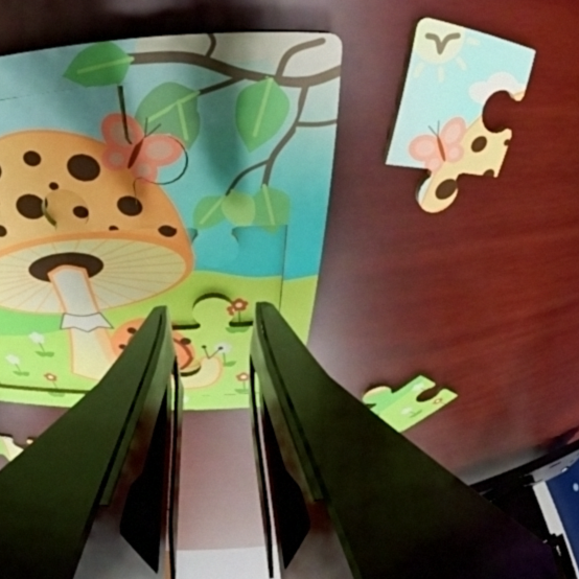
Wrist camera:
* **measured depth of point <62, 238> (metres):** 0.11
* **depth of point <293, 355> (metres):** 0.08
* **camera-nearest of point <554, 307> and point <286, 167>:** point <286, 167>
